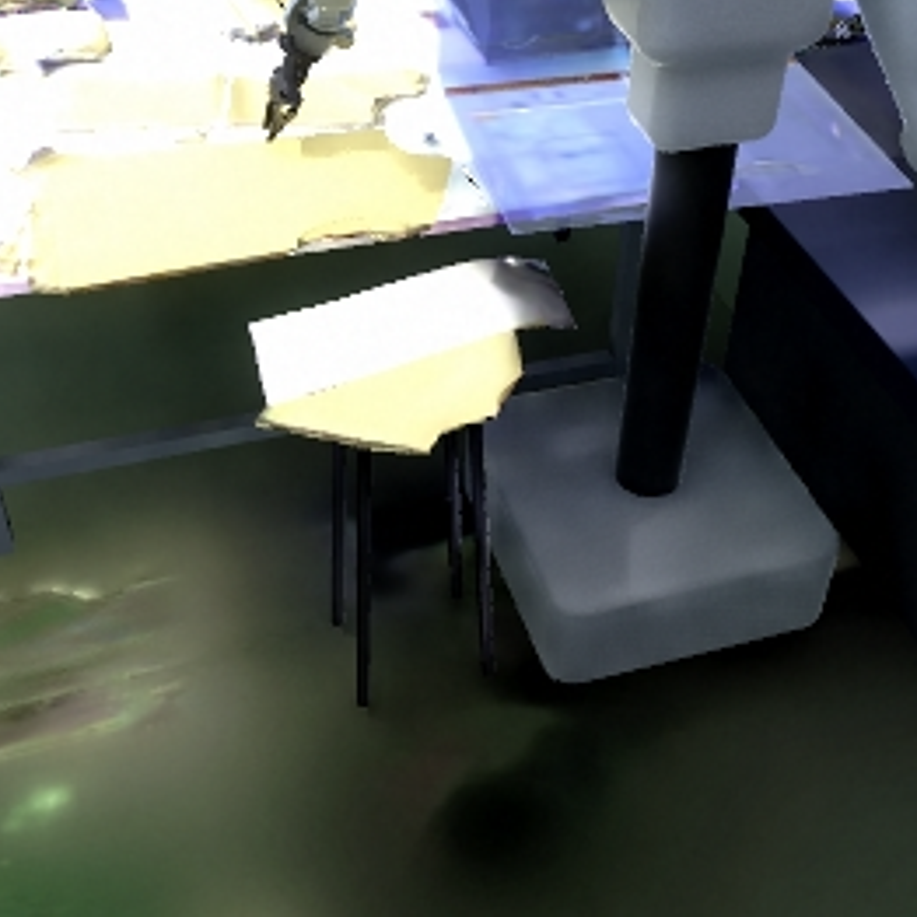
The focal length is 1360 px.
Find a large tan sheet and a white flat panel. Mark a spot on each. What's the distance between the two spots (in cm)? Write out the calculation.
Large tan sheet: at (211, 187), depth ≈ 234.3 cm
White flat panel: at (299, 337), depth ≈ 222.0 cm
Offset across the image ≈ 31.7 cm
Depth offset = 234.3 - 222.0 = 12.3 cm
Distance = sqrt(offset across the image^2 + depth offset^2) = sqrt(31.7^2 + 12.3^2) = 34.0 cm
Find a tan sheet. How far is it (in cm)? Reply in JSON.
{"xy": [439, 404], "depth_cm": 213.4}
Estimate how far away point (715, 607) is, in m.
2.443
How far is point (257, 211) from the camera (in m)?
2.293
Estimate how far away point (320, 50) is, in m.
2.317
